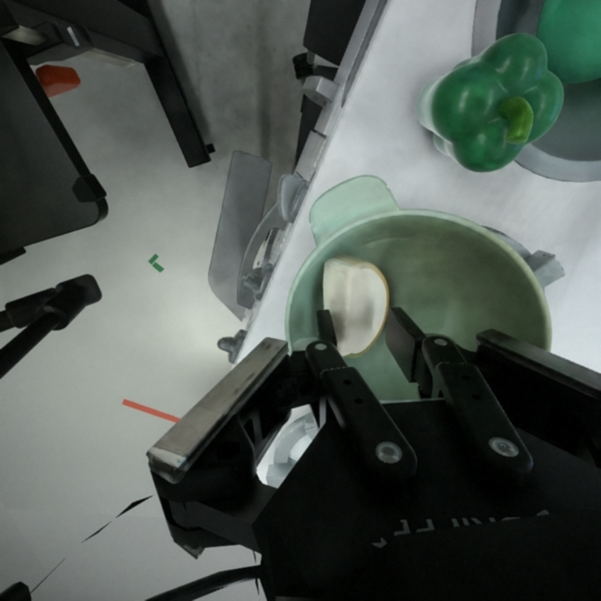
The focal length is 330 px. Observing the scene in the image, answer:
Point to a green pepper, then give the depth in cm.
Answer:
(476, 133), 13.5 cm

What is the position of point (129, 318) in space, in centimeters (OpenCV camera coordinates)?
(-67.9, 7.3, 130.0)

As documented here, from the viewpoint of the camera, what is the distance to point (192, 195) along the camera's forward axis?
106.4cm

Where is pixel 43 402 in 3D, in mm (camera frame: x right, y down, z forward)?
(-1205, 479, 1533)

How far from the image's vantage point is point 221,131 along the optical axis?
0.972m

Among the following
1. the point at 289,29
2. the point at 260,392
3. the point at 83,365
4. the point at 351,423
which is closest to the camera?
the point at 351,423

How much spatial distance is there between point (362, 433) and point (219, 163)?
1.077m

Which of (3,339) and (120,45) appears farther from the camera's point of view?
(3,339)

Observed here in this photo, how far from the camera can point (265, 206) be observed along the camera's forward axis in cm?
107.8

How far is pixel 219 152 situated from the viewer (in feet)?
3.285

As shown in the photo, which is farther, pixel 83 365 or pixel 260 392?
pixel 83 365

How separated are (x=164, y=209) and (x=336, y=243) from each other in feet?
3.504

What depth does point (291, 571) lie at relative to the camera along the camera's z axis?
5.8 centimetres

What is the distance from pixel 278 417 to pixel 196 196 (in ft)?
3.513

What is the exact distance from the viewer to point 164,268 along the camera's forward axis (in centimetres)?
119.0

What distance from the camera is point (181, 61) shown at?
0.891m

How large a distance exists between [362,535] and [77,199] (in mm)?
395

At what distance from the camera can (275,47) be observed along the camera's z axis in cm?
87.4
